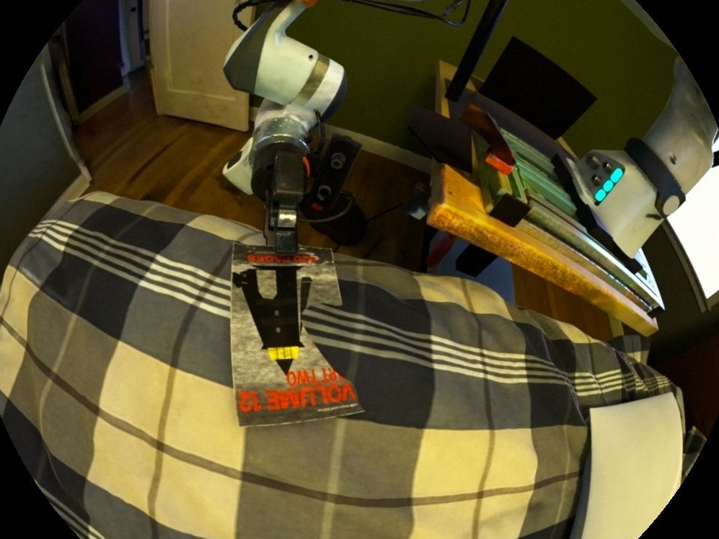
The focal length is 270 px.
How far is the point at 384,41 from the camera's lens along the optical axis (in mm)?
1003

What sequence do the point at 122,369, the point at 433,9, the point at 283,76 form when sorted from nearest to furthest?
the point at 122,369, the point at 283,76, the point at 433,9

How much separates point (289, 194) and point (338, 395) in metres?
0.18

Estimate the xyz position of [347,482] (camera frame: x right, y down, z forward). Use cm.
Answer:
(-0.9, 17.5, 17.0)

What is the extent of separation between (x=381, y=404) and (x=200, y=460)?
0.547 ft

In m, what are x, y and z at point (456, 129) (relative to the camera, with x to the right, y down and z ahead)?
(0.167, -0.242, 0.396)

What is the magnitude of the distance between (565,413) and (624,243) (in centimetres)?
25.4

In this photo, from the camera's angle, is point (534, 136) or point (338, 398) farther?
point (534, 136)

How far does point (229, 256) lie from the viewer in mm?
261

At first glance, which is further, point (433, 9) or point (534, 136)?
point (433, 9)

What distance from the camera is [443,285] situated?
0.36 metres

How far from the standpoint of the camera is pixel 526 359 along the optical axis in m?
0.29

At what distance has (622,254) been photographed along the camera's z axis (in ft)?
0.88

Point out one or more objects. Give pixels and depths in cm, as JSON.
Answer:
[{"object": "book", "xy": [262, 380], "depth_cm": 19.0}]

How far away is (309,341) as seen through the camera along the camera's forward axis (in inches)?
8.76

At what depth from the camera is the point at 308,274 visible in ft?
0.85

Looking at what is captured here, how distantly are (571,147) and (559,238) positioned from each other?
152.4 centimetres

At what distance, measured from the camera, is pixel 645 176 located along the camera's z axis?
0.637 feet
